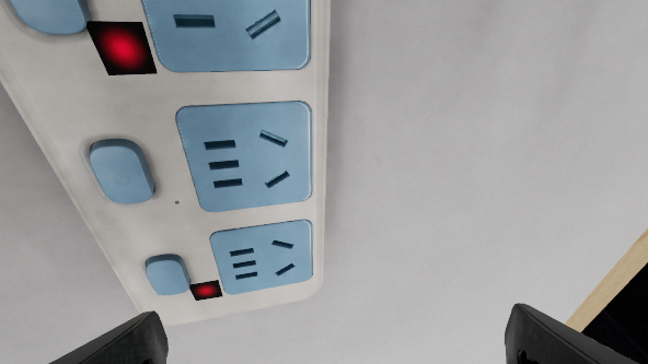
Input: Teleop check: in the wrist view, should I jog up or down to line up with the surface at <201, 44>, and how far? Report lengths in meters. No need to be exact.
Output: up by 0.07 meters
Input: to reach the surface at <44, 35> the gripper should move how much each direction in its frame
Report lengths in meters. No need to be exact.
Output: left by 0.06 meters / up by 0.07 meters / forward by 0.01 meters
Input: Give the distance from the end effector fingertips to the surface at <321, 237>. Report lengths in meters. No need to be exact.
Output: 0.04 meters
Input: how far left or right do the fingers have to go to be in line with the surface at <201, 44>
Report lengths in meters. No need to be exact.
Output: left by 0.03 meters
